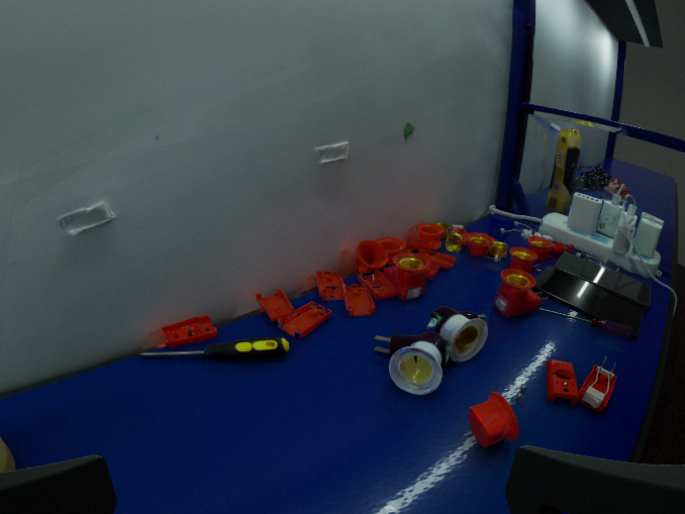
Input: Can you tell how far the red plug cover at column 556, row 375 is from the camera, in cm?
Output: About 31.3 centimetres
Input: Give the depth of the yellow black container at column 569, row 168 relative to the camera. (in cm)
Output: About 70.8 centimetres
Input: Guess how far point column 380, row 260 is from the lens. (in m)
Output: About 0.493 metres
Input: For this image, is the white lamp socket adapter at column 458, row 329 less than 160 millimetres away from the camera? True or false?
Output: False
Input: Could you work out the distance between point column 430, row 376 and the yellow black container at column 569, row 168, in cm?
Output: About 64.6 centimetres
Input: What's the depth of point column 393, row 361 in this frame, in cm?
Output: About 31.4 centimetres
